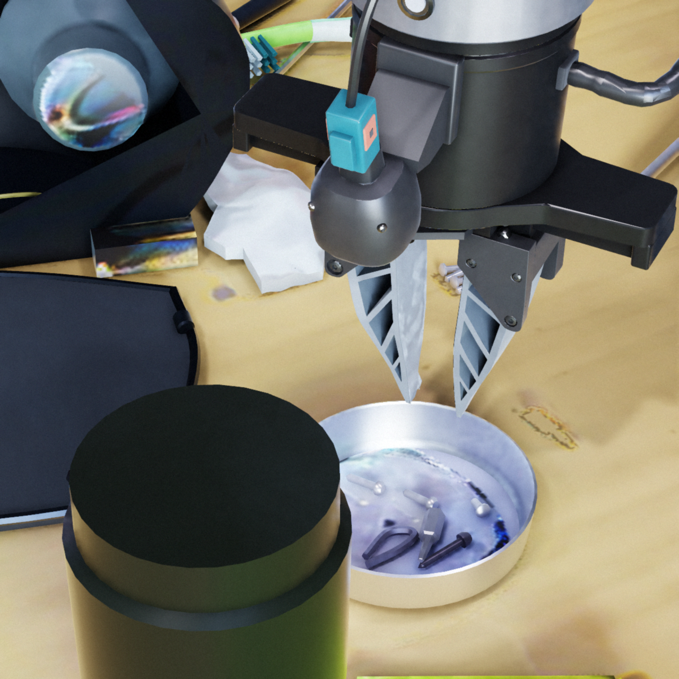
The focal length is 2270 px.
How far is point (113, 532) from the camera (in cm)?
53.6
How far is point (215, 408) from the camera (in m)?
0.570
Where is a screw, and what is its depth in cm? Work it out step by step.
Pixel: (463, 536)
Endpoints: (421, 568), (470, 535)
Span in the image = √((470 − 421)² + (568 − 535)²) = 59 px
Physical span ≈ 2.1 cm
Distance from the camera = focal length × physical span / span in the image = 2270 × 2.1 / 59 = 80.8 cm
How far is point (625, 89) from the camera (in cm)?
66.3
